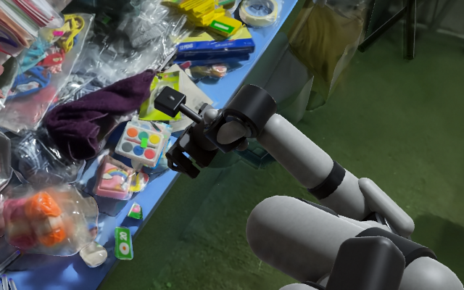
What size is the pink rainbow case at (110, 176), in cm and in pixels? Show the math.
Physical size ≈ 8.3 cm
Opposite edges: (96, 173), (134, 183)
Apparent size = sqrt((134 - 96)^2 + (183 - 173)^2) = 39 px
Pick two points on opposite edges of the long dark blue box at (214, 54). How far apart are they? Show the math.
Physical size ≈ 7.0 cm
Opposite edges: (213, 39), (215, 67)
Apparent size = sqrt((215 - 213)^2 + (67 - 39)^2) = 28 px
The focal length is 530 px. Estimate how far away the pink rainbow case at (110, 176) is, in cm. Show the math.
Depth = focal length * physical size / apparent size = 530 * 8.3 / 39 = 112.8 cm
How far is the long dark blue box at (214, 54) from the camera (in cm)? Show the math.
Depth = focal length * physical size / apparent size = 530 * 7.0 / 28 = 132.5 cm
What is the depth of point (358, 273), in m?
0.347
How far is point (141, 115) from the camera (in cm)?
119.2
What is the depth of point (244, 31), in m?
1.401
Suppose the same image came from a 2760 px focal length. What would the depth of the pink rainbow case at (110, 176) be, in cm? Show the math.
Depth = focal length * physical size / apparent size = 2760 * 8.3 / 39 = 587.4 cm
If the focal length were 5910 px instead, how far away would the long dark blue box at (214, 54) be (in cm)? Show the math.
Depth = focal length * physical size / apparent size = 5910 * 7.0 / 28 = 1477.5 cm
